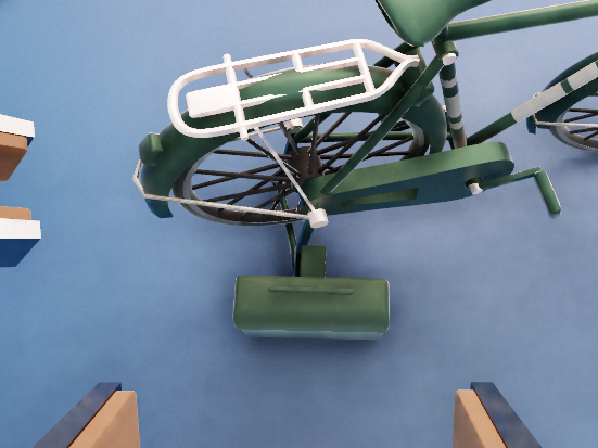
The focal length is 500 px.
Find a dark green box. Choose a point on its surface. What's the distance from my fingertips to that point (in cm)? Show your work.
Where the fingertips would meet: pixel (296, 427), depth ≈ 8.7 cm
Dark green box: pixel (301, 301), depth ≈ 13.0 cm
Ahead = object depth - fingertip depth = 13.0 - 8.7 = 4.3 cm
Right of the fingertips ≈ -0.2 cm
Down from the fingertips ≈ -1.6 cm
Total distance = √(ahead² + right² + down²) = √(4.3² + (-0.2)² + (-1.6)²) = 4.6 cm
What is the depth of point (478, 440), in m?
0.072
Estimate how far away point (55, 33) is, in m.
0.194
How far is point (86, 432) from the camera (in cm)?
7.3
